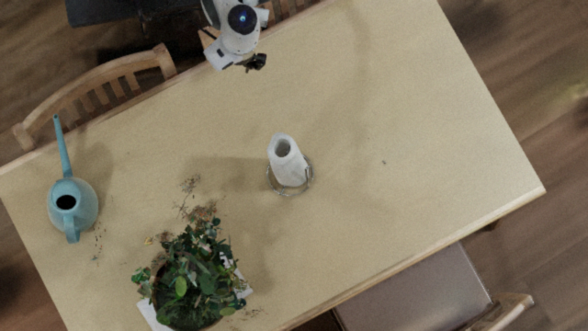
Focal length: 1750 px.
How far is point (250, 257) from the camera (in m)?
4.680
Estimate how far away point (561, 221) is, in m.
5.433
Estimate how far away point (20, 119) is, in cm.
551.9
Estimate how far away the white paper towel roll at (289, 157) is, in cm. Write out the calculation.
Physical span ≈ 8.4 cm
Edge pixels: (272, 167), (300, 152)
Span in the image = √((300 − 272)² + (167 − 152)²) = 32 px
Distance from the camera = focal length × physical span / span in the image = 1750 × 8.4 / 32 = 459.4 cm
